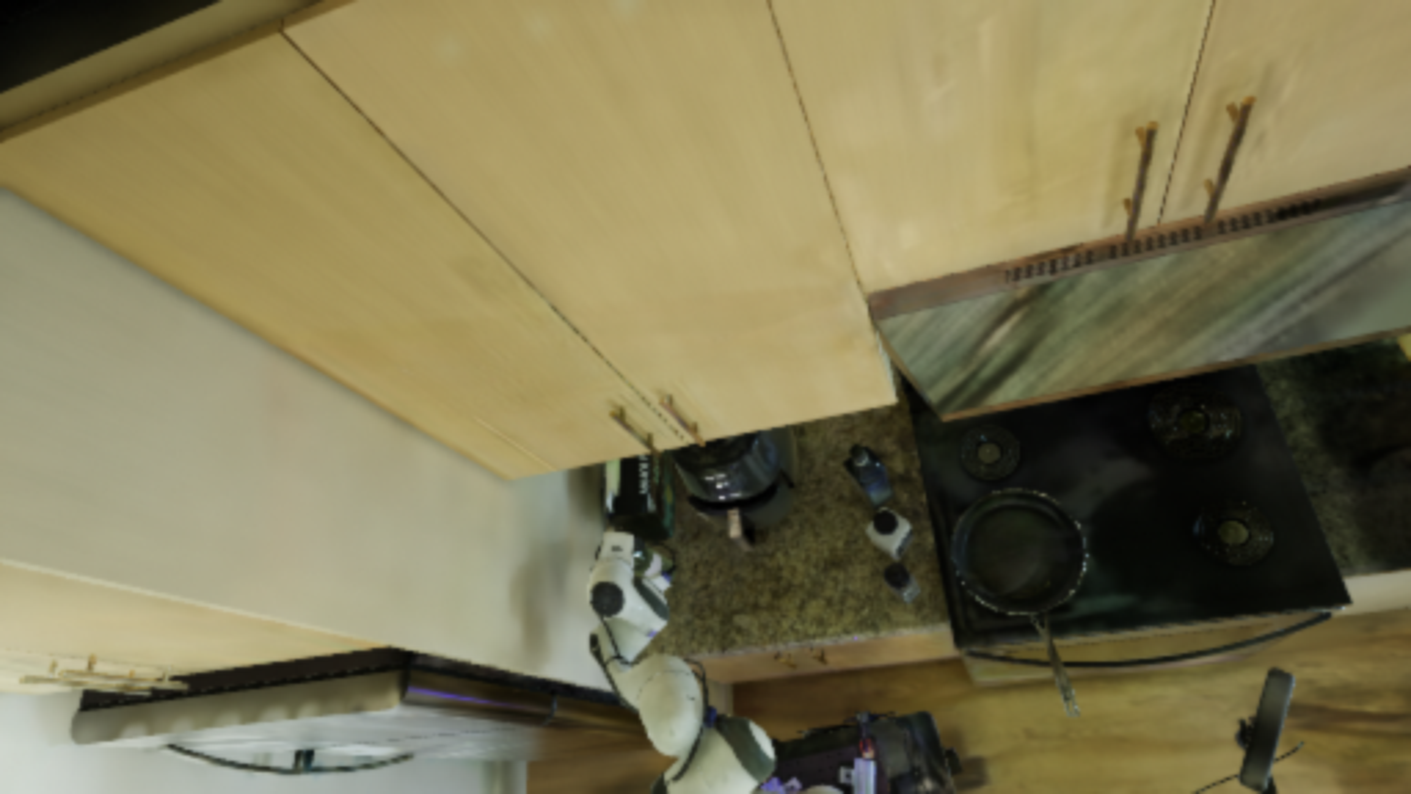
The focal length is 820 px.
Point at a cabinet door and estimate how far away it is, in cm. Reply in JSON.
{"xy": [224, 202], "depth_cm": 91.2}
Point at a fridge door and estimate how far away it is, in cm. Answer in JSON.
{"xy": [249, 723], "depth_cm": 141.4}
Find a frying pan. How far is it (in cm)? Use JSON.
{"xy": [1023, 522], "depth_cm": 184.8}
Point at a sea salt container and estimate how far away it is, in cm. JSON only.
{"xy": [888, 538], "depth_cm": 186.6}
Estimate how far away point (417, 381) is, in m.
1.311
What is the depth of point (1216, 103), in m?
0.872
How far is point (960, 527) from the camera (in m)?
1.853
